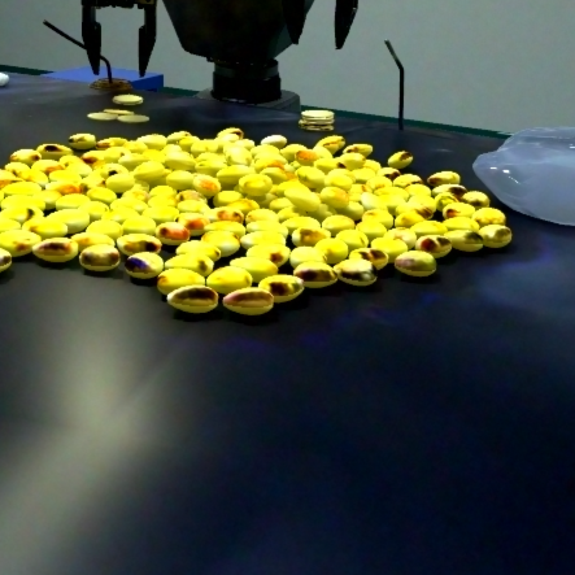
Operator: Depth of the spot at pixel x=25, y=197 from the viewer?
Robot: Around 65.8 centimeters.
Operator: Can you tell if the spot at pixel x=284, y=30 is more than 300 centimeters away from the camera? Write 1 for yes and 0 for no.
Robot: 0
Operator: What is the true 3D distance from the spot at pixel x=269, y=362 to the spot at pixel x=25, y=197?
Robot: Around 27.8 centimeters.
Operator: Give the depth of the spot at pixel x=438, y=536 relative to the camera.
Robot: Around 34.5 centimeters.
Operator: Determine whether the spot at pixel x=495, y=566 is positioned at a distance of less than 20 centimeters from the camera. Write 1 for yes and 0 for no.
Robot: 0
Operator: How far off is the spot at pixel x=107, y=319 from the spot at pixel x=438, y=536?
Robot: Around 23.3 centimeters.
